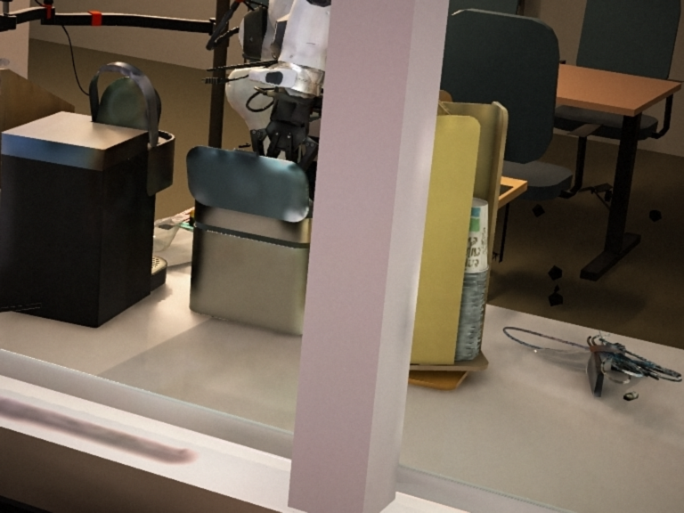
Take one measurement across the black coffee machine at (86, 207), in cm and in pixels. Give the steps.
Real size ≈ 43.8 cm
Edges: (84, 325), (89, 85)
Size in pixels = √((89 - 84)² + (325 - 85)²) = 240 px
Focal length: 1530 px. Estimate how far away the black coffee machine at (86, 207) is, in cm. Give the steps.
Depth = focal length · real size / size in pixels = 1530 · 43.8 / 240 = 279.2 cm
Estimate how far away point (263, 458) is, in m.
2.005
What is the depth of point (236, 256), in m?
2.774
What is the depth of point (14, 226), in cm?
271.0
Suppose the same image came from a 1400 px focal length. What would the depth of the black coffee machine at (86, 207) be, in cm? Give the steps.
Depth = focal length · real size / size in pixels = 1400 · 43.8 / 240 = 255.5 cm
